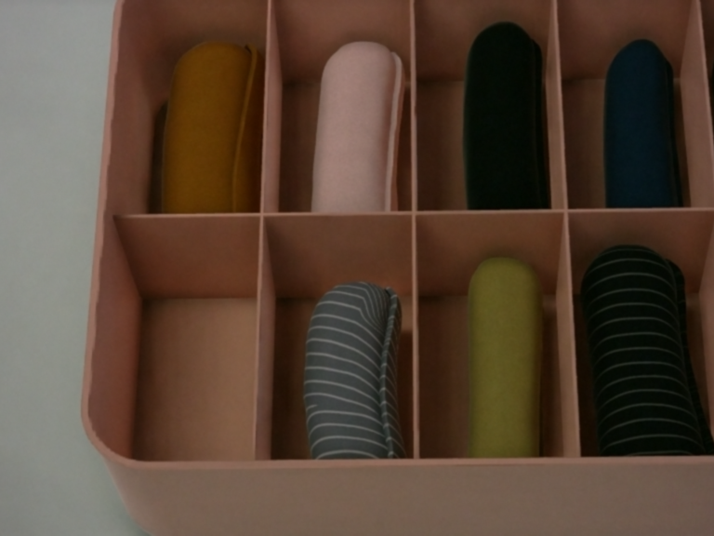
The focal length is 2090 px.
Input: Please report the distance between the lens and the grey rolled cloth at <355, 387>. [inches] A rough figure will do. Answer in a sentence.
Output: Judging by eye, the grey rolled cloth at <355, 387> is 32 inches from the camera.
Input: From this vantage point, how far off is the olive yellow rolled cloth at <509, 309>? [inches] A rough figure will do. Answer in a sentence.
Output: The depth of the olive yellow rolled cloth at <509, 309> is 33 inches.
Input: How far into the scene is the spot at <261, 511>, counting from the camera? [inches] A rough figure will do. Answer in a sentence.
Output: Measured from the camera, the spot at <261, 511> is 31 inches away.
Input: how far away is the dark blue rolled cloth at <638, 93> from the camera in this shot
[inches] A rough figure will do. Answer in a sentence.
Output: The distance between the lens and the dark blue rolled cloth at <638, 93> is 35 inches.
Input: Depth to the black striped rolled cloth at <629, 370>, please. [inches] A rough figure will do. Answer in a sentence.
Output: In camera coordinates, the black striped rolled cloth at <629, 370> has a depth of 31 inches.
Input: Can you tell how far the spot at <536, 264> is from the camera? [inches] A rough figure will do. Answer in a sentence.
Output: The scene depth at the spot at <536, 264> is 34 inches.
